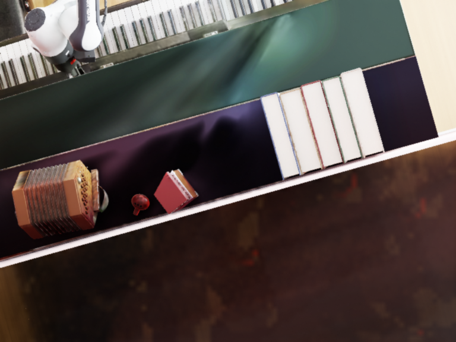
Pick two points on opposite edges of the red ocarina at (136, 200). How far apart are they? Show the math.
Real span ≈ 4.6 cm
Edges: (133, 195), (143, 210)
Span in the image = √((143 - 133)² + (210 - 195)²) = 18 px
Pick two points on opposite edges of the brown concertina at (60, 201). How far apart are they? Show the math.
Real span ≈ 17.4 cm
Edges: (54, 166), (66, 231)
Span in the image = √((66 - 54)² + (231 - 166)²) = 66 px
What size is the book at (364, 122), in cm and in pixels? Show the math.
Real span ≈ 19.6 cm
Edges: (350, 70), (373, 153)
Span in the image = √((373 - 350)² + (153 - 70)²) = 86 px
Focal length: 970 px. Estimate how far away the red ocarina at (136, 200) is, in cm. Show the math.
Depth = focal length · real span / span in the image = 970 · 4.6 / 18 = 247.9 cm
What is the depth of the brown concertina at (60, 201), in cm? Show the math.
Depth = focal length · real span / span in the image = 970 · 17.4 / 66 = 255.7 cm
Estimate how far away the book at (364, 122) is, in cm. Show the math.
Depth = focal length · real span / span in the image = 970 · 19.6 / 86 = 221.1 cm
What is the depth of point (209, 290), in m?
3.923
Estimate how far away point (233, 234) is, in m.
3.902
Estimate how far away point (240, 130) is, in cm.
257.0
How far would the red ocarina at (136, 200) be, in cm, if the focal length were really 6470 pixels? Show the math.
Depth = focal length · real span / span in the image = 6470 · 4.6 / 18 = 1653.4 cm
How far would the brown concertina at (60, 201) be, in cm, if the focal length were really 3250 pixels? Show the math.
Depth = focal length · real span / span in the image = 3250 · 17.4 / 66 = 856.8 cm
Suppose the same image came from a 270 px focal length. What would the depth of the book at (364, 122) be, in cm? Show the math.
Depth = focal length · real span / span in the image = 270 · 19.6 / 86 = 61.5 cm
